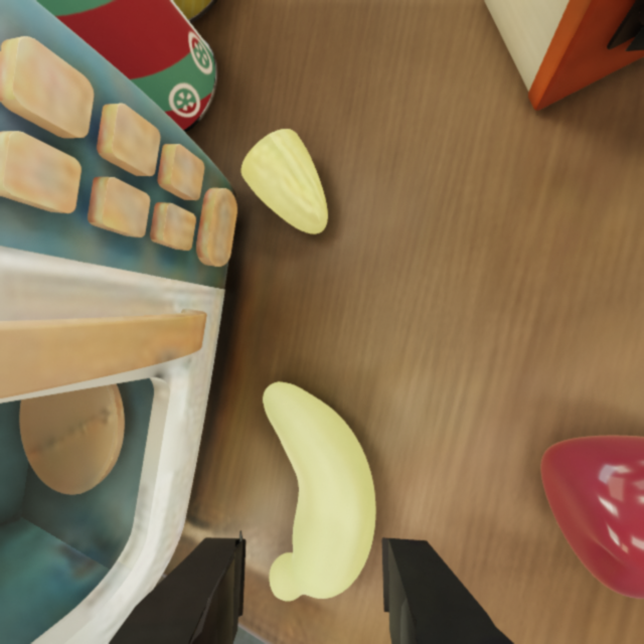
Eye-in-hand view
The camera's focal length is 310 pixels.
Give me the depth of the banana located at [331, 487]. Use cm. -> About 11.8 cm.
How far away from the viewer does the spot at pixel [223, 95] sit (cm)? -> About 16.8 cm.
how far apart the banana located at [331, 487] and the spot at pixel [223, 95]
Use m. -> About 0.201 m.
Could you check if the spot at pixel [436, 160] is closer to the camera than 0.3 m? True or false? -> True.
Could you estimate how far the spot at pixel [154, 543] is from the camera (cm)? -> About 14.5 cm.
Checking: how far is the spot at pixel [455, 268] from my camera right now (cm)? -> About 13.0 cm.
